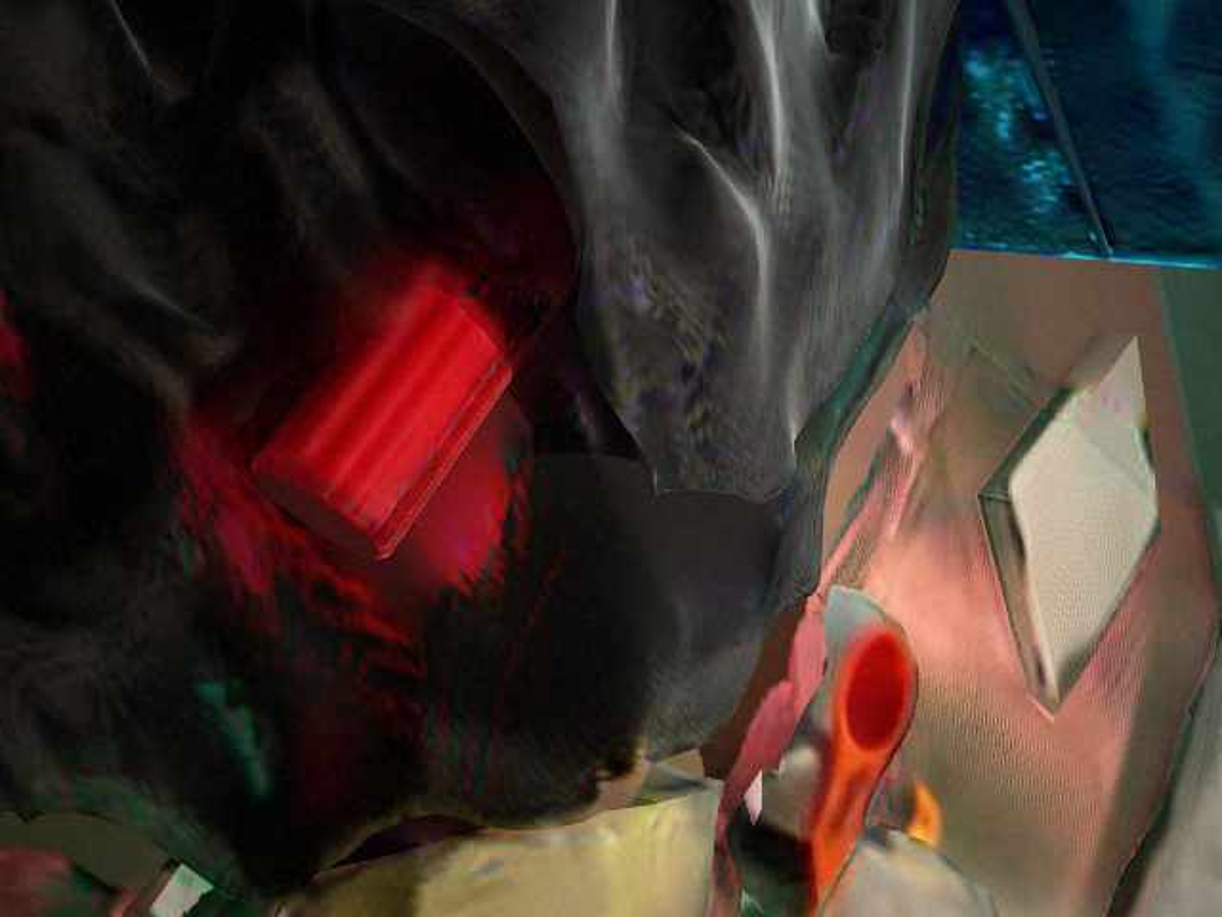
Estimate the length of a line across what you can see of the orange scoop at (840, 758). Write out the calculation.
Physical size: about 15.4 cm
Edge pixels: (813, 857), (884, 607)
Apparent size = sqrt((884 - 813)^2 + (857 - 607)^2) = 260 px
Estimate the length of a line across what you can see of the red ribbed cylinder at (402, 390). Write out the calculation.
Physical size: about 9.8 cm
Edge pixels: (309, 525), (546, 183)
Apparent size = sqrt((546 - 309)^2 + (525 - 183)^2) = 416 px
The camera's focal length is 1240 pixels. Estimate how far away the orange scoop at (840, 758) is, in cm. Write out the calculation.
Depth = focal length * physical size / apparent size = 1240 * 15.4 / 260 = 73.4 cm
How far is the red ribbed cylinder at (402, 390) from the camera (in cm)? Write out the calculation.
Depth = focal length * physical size / apparent size = 1240 * 9.8 / 416 = 29.2 cm
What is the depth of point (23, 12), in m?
0.254
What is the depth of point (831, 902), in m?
0.771
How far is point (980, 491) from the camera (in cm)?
97.1
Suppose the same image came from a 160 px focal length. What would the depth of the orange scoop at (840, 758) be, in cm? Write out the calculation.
Depth = focal length * physical size / apparent size = 160 * 15.4 / 260 = 9.5 cm
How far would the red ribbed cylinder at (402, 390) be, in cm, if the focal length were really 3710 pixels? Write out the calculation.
Depth = focal length * physical size / apparent size = 3710 * 9.8 / 416 = 87.4 cm
